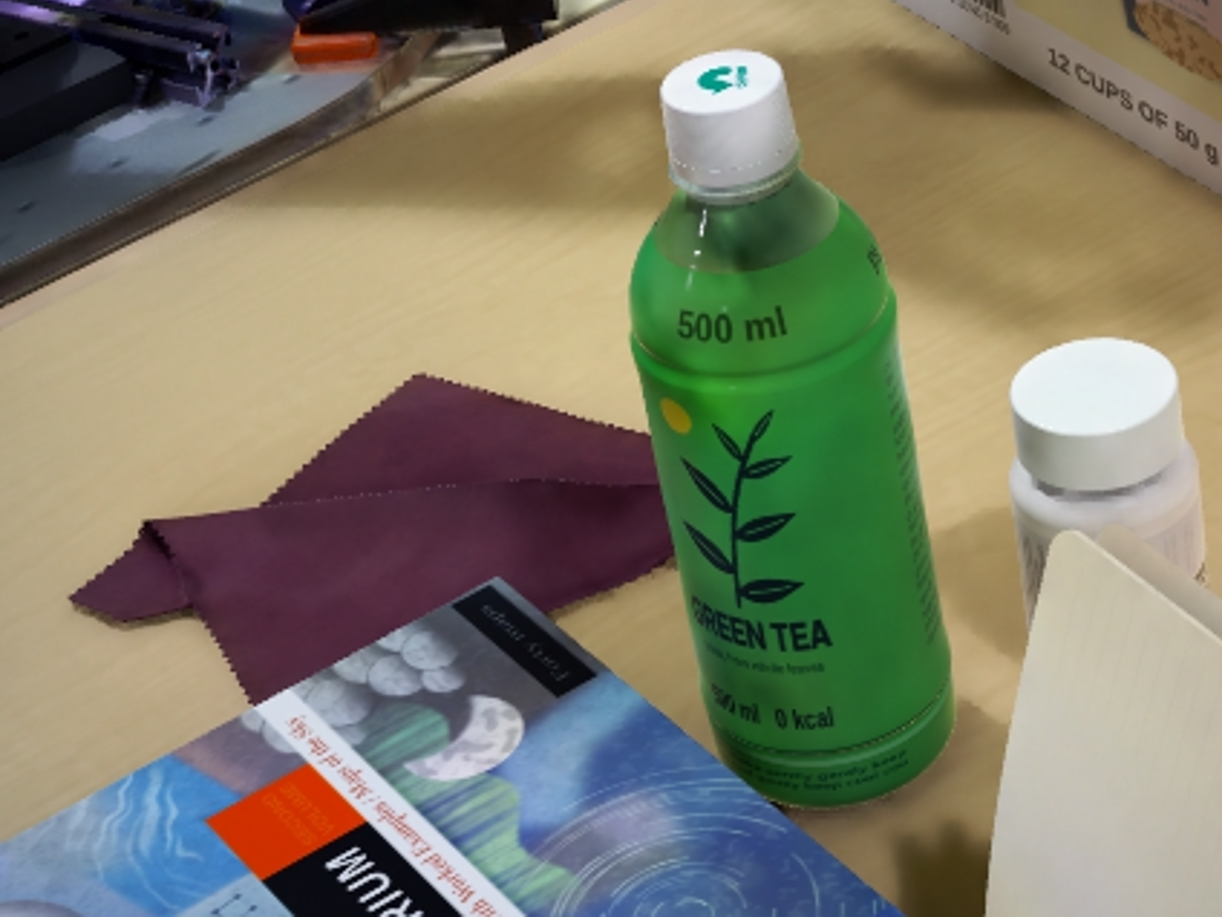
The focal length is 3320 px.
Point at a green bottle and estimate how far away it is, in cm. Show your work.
Position in the image: (848, 552)
Edge pixels: (663, 499), (919, 459)
Apparent span = sqrt((919 - 663)^2 + (499 - 459)^2) = 259 px
True span ≈ 6.6 cm
Distance = focal length * true span / apparent span = 3320 * 6.6 / 259 = 84.6 cm
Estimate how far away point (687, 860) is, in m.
0.834
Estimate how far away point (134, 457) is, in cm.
107.5
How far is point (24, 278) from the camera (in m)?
1.245
